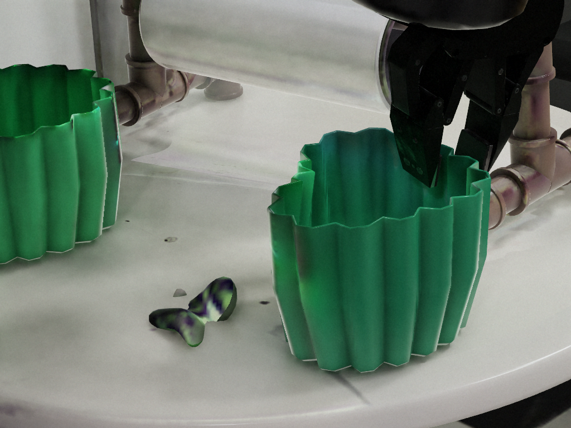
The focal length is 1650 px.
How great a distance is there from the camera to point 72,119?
1090mm

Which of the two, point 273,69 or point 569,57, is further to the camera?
point 569,57

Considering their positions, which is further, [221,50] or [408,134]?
[221,50]

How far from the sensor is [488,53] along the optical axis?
92.9 centimetres

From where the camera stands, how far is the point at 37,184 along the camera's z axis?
3.557 feet

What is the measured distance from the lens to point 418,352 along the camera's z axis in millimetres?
968

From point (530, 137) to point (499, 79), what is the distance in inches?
5.85

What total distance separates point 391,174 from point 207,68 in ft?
0.817

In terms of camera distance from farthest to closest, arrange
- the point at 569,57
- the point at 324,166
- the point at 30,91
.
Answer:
the point at 569,57 > the point at 30,91 > the point at 324,166

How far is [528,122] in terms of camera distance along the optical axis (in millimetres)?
1102

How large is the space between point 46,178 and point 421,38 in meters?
0.298

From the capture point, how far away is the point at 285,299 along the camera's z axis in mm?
945

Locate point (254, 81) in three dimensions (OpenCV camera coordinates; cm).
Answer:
(-2.3, -9.8, 121.1)

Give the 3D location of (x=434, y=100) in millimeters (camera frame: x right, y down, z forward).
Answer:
(85, -65, 942)

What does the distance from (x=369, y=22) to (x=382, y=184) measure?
13.7 cm

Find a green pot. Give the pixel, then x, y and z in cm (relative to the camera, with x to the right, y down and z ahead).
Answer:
(388,275), at (5.8, 3.5, 92.4)

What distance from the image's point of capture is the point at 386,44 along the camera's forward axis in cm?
111.7

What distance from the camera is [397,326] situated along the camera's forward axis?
94.0 centimetres
